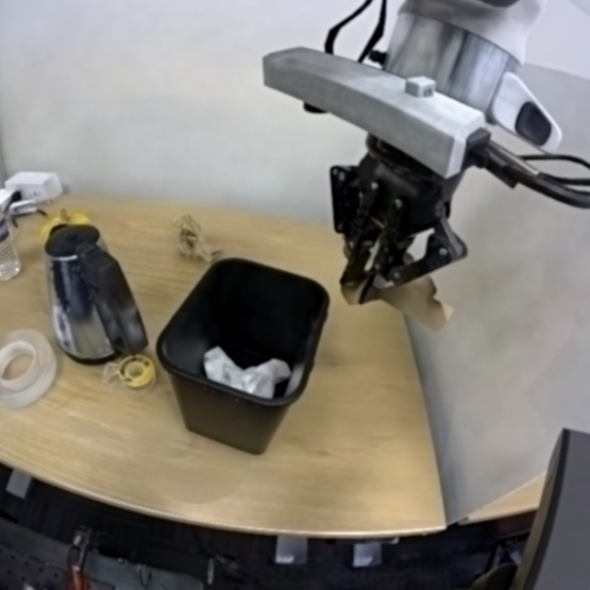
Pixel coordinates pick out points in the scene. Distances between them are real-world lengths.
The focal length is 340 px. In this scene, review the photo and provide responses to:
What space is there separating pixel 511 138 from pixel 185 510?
630 mm

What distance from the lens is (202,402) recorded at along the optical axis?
32.6 cm

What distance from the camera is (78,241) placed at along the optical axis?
14.26 inches

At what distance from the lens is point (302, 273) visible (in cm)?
69.6

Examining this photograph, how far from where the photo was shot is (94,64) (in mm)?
612

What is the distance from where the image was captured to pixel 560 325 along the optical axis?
0.272 metres

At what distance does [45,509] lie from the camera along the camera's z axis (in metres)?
0.805

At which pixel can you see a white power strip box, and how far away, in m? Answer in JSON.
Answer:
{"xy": [49, 185], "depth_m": 0.742}

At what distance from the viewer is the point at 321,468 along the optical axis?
40.2cm

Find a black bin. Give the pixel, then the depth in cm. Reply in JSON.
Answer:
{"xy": [216, 315], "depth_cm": 45.6}

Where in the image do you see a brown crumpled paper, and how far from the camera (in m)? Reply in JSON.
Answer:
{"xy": [194, 241], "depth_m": 0.655}

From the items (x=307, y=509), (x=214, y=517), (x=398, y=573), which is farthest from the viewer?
(x=398, y=573)

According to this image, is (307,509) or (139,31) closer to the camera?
(307,509)

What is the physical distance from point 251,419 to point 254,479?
117 mm

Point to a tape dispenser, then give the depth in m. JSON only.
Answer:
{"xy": [145, 380], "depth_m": 0.429}

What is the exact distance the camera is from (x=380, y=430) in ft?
1.501

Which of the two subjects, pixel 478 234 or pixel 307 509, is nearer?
pixel 307 509

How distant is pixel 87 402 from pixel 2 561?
0.974 feet

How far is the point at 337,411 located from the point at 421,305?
234 millimetres

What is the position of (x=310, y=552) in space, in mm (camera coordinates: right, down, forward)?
(58, 857, 924)

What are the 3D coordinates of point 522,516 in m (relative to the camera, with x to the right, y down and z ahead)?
(0.635, 0.608, 0.667)
